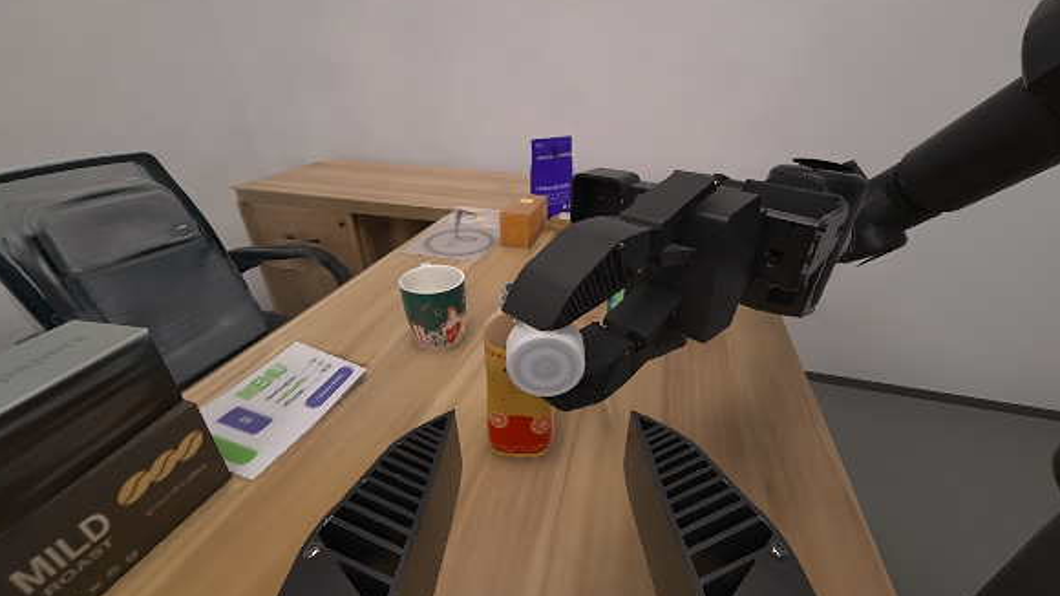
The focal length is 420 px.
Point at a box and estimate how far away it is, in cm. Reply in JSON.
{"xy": [103, 538], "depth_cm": 32.1}
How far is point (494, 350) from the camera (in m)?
0.377
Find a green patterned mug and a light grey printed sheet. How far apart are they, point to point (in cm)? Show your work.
Green patterned mug: pixel (430, 322), depth ≈ 57.0 cm
Light grey printed sheet: pixel (465, 238), depth ≈ 96.8 cm
Difference across the image ≈ 17.0 cm
Depth difference = 96.8 - 57.0 = 39.8 cm
Distance = sqrt(difference across the image^2 + depth difference^2) = sqrt(17.0^2 + 39.8^2) = 43.3 cm
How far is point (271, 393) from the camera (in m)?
0.517
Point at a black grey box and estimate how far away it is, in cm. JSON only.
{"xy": [0, 461], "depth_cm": 26.3}
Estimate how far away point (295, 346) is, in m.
0.587
